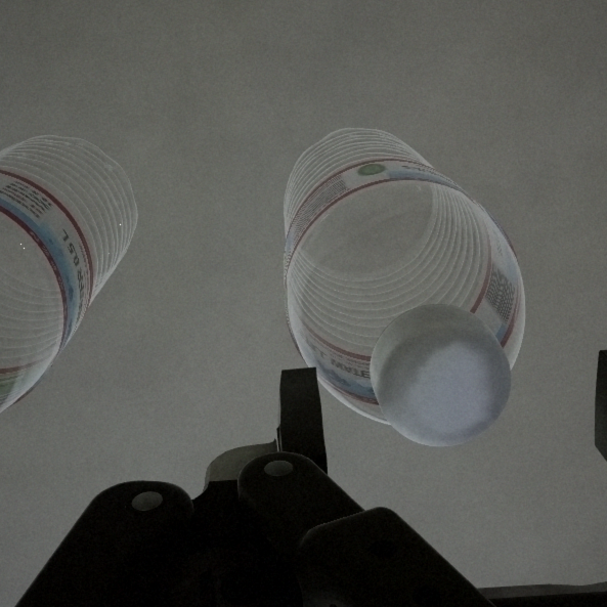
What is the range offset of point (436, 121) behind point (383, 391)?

About 176mm.

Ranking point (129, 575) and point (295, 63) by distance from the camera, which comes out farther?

Point (295, 63).

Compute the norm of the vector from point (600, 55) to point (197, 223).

About 182mm.

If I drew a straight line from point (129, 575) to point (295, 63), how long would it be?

About 268mm.

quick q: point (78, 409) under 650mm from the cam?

Yes.

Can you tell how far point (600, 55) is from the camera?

About 338mm.

